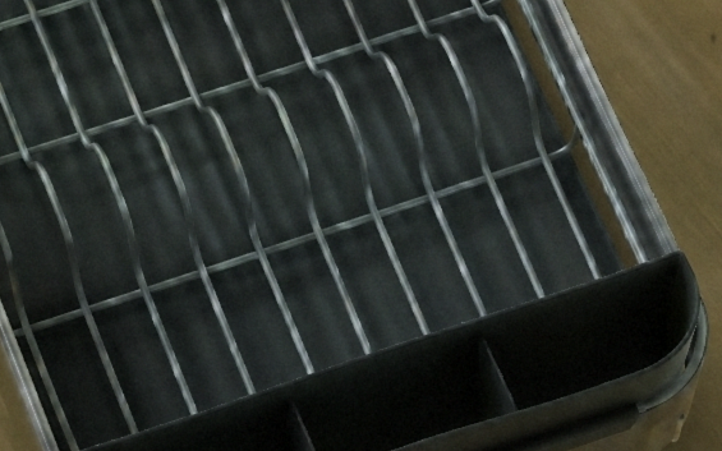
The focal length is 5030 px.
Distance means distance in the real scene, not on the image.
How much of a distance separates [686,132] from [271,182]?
0.725 ft

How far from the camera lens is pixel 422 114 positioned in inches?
99.84

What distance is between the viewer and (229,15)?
253.1 centimetres

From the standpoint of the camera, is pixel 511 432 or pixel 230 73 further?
pixel 230 73

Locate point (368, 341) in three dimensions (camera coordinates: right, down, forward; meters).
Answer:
(0.004, 0.057, 2.473)

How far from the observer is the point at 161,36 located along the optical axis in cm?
255.4

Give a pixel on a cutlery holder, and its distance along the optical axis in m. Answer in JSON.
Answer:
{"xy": [510, 387], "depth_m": 2.412}

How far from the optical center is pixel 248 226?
2.47m

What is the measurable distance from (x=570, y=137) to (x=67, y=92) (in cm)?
26.2

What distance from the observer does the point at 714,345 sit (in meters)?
2.52

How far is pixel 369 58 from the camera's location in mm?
2551

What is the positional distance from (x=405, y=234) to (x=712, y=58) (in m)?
0.20

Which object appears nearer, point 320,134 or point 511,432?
point 511,432

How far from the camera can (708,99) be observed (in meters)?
2.58

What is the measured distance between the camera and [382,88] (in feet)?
8.34

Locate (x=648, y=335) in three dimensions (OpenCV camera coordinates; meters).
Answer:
(0.139, 0.053, 2.422)

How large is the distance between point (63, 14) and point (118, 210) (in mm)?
118
